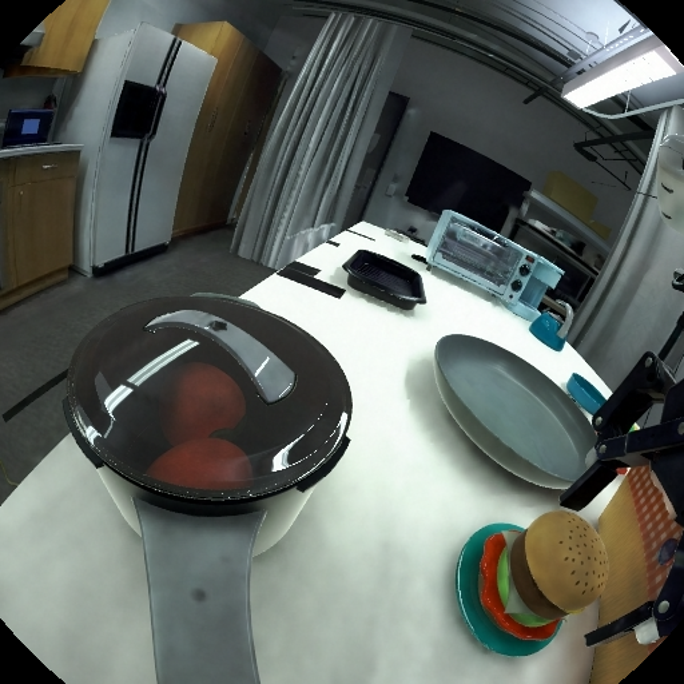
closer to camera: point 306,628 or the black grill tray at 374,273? point 306,628
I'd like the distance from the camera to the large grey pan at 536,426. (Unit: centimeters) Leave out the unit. 30.2
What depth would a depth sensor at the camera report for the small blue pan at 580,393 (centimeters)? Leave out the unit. 42.9
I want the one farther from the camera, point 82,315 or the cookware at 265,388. point 82,315
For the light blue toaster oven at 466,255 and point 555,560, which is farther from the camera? light blue toaster oven at 466,255
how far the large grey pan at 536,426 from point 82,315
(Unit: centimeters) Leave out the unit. 187.0
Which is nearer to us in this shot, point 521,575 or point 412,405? point 521,575
